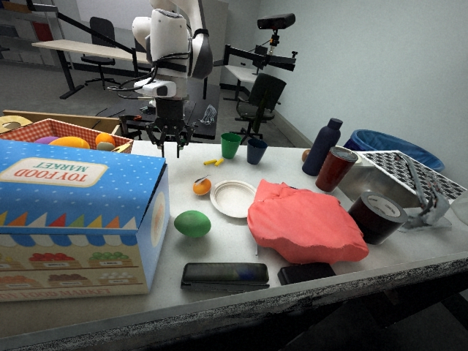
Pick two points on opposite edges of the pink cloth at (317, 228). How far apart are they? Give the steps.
Physical size ≈ 28.6 cm
Edge pixels: (248, 214), (362, 237)
Size in the image = sqrt((362 - 248)^2 + (237 - 214)^2) = 116 px
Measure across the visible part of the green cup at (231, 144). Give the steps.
Physical size ≈ 10.5 cm
Edge pixels: (231, 133), (231, 159)
Size in the image = 159 - 133 = 26 px
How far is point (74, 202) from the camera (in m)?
0.24
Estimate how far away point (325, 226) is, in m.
0.44
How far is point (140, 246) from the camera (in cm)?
25.3
